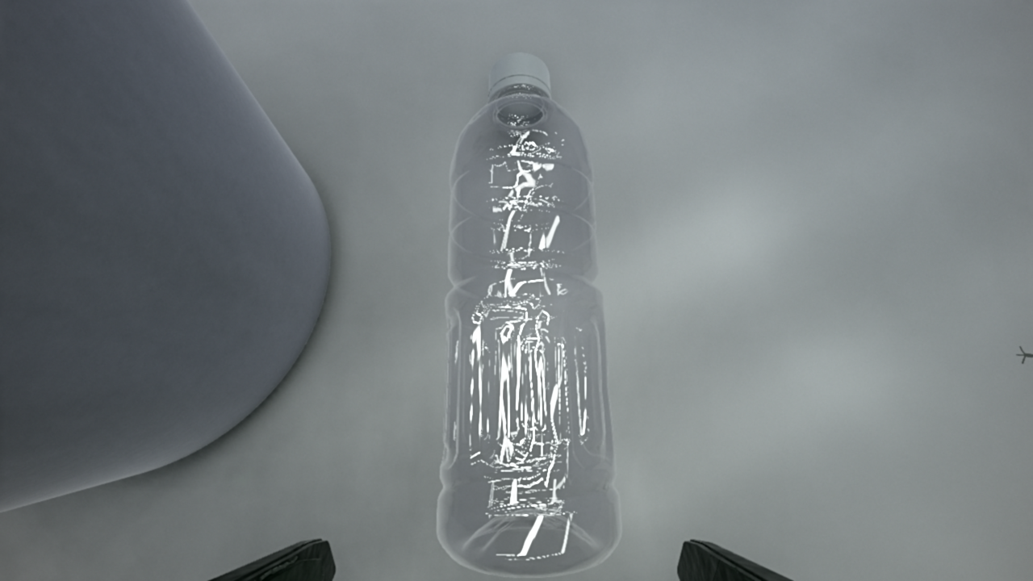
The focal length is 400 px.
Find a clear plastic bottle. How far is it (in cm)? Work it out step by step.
Position in the image: (509, 406)
Opposite edges: (529, 83), (529, 577)
Size in the image = 577 - 83 = 494 px
Physical size ~ 17.4 cm
Depth = focal length * physical size / size in the image = 400 * 17.4 / 494 = 14.1 cm
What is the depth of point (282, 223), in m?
0.157
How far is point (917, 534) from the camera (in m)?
0.176
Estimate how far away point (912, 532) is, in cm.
17.6
